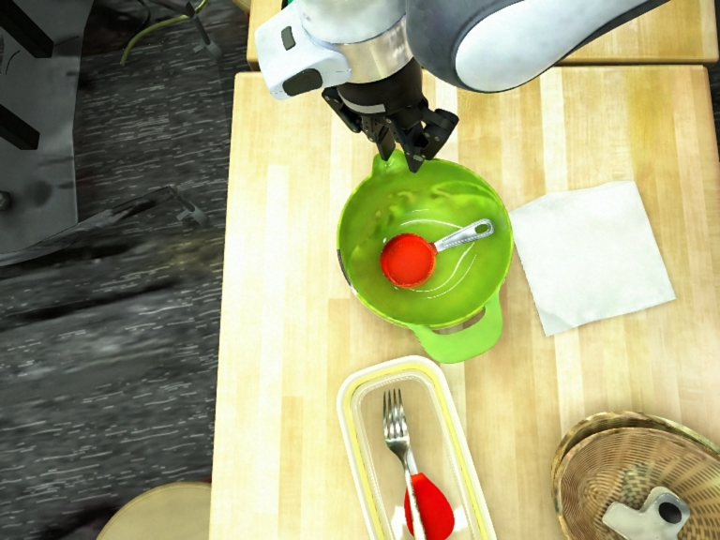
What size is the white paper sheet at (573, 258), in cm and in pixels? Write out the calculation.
True size ≈ 15.6 cm
Edge pixels: (525, 274), (652, 233)
Apparent size = √((652 - 525)² + (274 - 233)²) = 133 px
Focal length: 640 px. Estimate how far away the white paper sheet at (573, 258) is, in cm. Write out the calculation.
Distance from the camera = focal length × true size / apparent size = 640 × 15.6 / 133 = 75.1 cm
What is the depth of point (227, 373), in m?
0.749
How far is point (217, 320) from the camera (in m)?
1.756
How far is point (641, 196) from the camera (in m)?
0.765
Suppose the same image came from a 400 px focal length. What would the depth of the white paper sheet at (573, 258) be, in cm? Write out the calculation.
Distance from the camera = focal length × true size / apparent size = 400 × 15.6 / 133 = 46.9 cm
